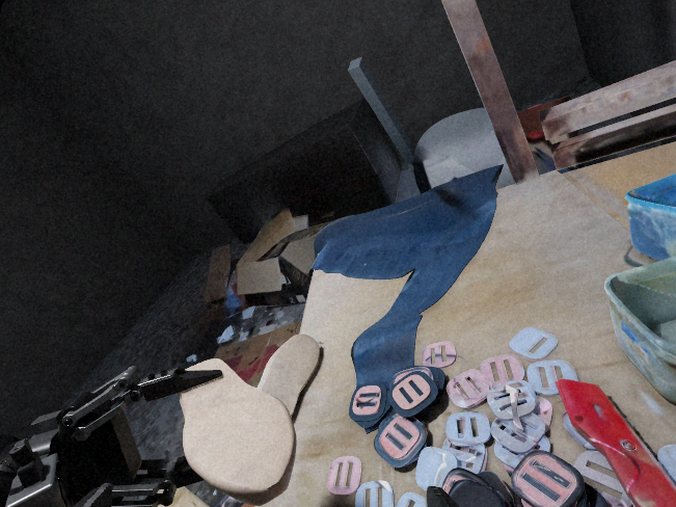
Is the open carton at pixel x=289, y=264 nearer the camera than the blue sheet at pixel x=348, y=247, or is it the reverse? blue sheet
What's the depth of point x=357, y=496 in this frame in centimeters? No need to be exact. 41
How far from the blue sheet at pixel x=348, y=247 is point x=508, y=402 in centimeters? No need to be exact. 53
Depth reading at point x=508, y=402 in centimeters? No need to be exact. 40
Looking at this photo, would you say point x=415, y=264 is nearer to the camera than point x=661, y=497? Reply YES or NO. NO
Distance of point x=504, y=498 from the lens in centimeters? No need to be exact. 33
